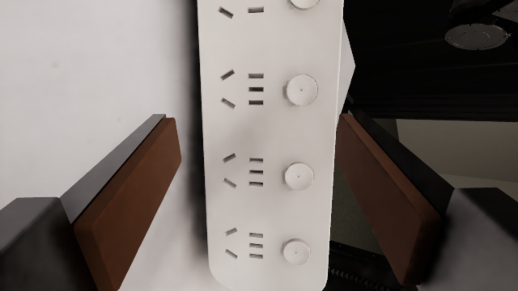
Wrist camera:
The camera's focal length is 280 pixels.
The left/right gap between the gripper fingers and the spot at pixel <150, 74> measures 53 millimeters to the left.
Aligning the TCP with the spot at pixel <55, 55> requires a shift to the left.
Along the gripper's pointing direction, the spot at pixel <150, 74> lies ahead of the fingertips by 63 millimeters.
The side-to-side move that centers the gripper on the spot at pixel <267, 120> is 5 millimeters to the right.
Counting only the direction the gripper points, the spot at pixel <267, 120> is ahead of the jaw tips by 50 millimeters.
Only counting the approach direction, the spot at pixel <55, 55> is forward of the fingertip plane by 33 millimeters.
